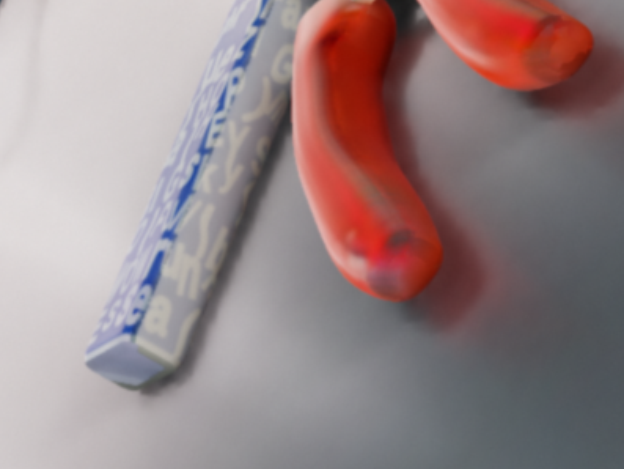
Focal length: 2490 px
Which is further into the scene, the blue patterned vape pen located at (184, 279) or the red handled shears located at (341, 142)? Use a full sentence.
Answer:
Comparing how far the blue patterned vape pen located at (184, 279) and the red handled shears located at (341, 142) are from the camera, the farther is the blue patterned vape pen.
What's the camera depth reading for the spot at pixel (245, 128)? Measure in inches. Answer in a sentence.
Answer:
The camera's distance to the spot at pixel (245, 128) comes out to 17.6 inches.
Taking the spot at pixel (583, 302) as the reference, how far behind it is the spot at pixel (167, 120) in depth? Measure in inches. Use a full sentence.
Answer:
The distance from the camera to the spot at pixel (167, 120) exceeds that to the spot at pixel (583, 302) by 8.7 inches.
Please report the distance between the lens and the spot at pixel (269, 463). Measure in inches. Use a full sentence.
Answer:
The spot at pixel (269, 463) is at a depth of 14.7 inches.
